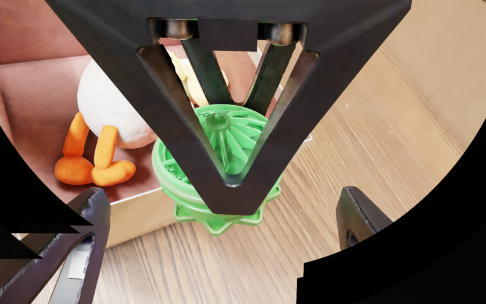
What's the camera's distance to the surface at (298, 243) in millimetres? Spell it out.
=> Three hundred eight millimetres
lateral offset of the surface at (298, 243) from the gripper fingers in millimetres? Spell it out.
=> Right by fifty-seven millimetres
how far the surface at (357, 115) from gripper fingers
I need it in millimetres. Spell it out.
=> Three hundred forty-three millimetres
